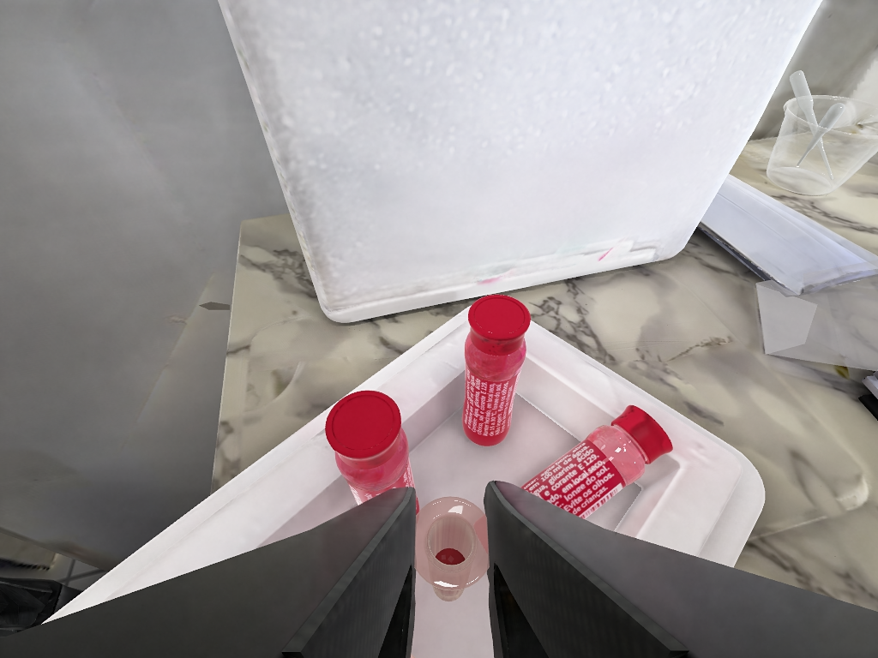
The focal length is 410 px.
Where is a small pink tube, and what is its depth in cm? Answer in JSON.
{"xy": [459, 558], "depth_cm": 8.9}
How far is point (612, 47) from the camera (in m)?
0.151
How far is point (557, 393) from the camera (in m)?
0.162
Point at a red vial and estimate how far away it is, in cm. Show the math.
Pixel: (484, 422)
Edge pixels: (465, 387), (515, 393)
Size in the image = √((515 − 465)² + (393 − 387)²) = 50 px
Actual size ≈ 1.7 cm
Depth = focal length × actual size ÷ size in the image = 410 × 1.7 ÷ 50 = 13.9 cm
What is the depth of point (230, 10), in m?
0.120
